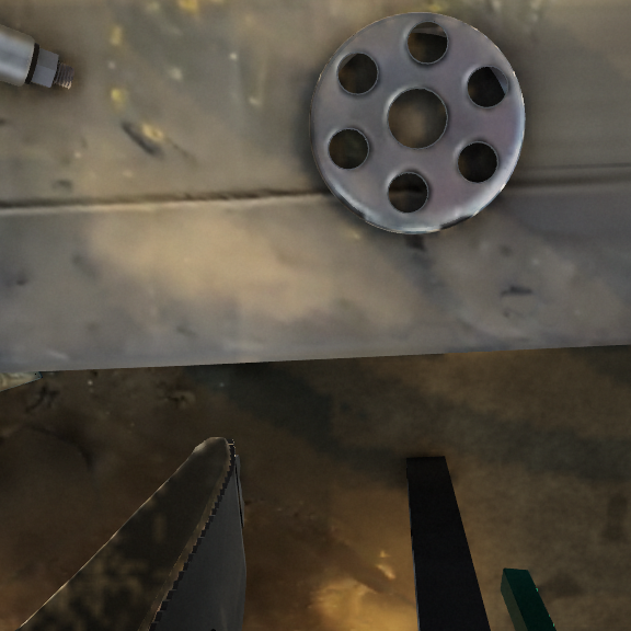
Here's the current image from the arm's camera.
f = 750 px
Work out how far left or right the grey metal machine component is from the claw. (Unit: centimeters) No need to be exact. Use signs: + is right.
-18
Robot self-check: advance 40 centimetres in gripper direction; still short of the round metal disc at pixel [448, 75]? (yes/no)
No
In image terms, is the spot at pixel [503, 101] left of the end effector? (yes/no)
No
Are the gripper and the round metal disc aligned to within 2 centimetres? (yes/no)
No
